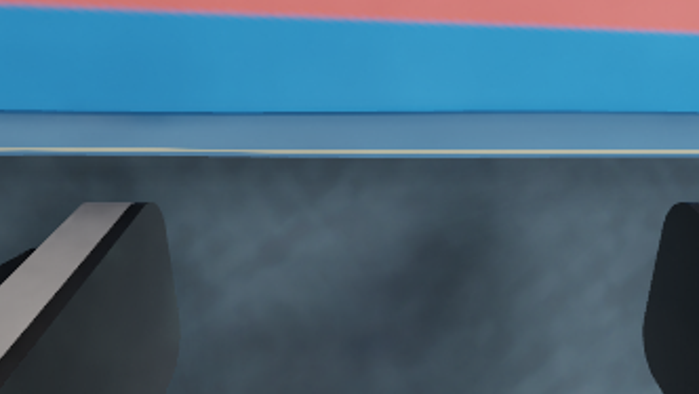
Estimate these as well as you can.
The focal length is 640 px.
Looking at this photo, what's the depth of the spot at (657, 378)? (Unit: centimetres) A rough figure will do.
7 centimeters.
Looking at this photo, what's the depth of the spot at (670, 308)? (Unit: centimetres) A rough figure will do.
7 centimeters.
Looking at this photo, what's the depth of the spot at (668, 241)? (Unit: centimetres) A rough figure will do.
7 centimeters.
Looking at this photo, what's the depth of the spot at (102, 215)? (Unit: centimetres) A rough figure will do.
6 centimeters.
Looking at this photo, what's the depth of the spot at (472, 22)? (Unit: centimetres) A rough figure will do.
5 centimeters.
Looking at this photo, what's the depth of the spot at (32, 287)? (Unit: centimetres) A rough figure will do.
5 centimeters.
